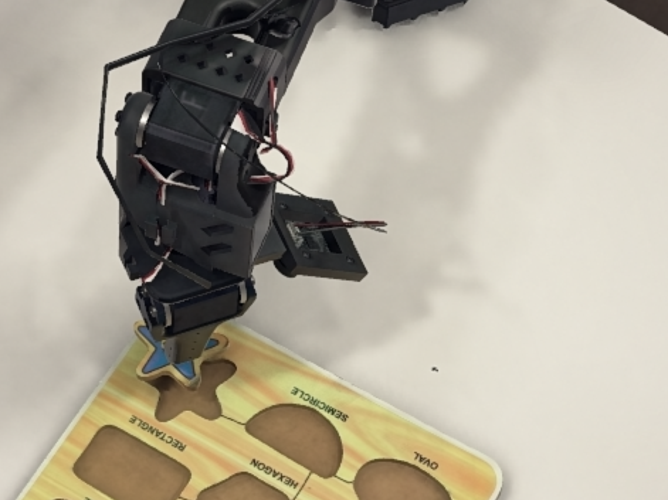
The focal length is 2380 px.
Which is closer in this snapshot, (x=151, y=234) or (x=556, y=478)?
(x=151, y=234)

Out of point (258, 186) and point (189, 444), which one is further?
point (189, 444)

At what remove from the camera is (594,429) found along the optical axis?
111.5 cm

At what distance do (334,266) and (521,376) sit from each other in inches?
5.02

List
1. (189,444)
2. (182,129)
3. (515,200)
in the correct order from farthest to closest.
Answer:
(515,200) > (189,444) > (182,129)

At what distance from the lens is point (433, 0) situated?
1.227 metres

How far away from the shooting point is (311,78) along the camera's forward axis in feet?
3.974

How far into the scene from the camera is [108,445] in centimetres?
109.6

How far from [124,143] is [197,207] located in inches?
1.61

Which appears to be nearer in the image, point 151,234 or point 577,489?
point 151,234

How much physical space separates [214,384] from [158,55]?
21.0 cm

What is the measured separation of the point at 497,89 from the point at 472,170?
5.3 centimetres

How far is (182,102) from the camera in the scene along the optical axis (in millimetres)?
951

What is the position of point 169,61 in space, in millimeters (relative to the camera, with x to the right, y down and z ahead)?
(-66, -76, 957)

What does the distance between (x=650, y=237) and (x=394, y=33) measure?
173 mm

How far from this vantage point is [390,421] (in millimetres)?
1104

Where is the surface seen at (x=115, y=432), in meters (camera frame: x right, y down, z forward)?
(-0.101, 0.084, 1.099)

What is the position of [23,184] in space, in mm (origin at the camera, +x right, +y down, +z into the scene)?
(-153, -32, 1170)

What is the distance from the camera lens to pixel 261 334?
1133 millimetres

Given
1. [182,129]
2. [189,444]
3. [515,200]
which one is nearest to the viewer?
[182,129]

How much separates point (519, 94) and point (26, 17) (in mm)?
255

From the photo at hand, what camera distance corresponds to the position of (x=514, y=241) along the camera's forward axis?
1167mm

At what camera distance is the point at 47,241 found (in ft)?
3.788
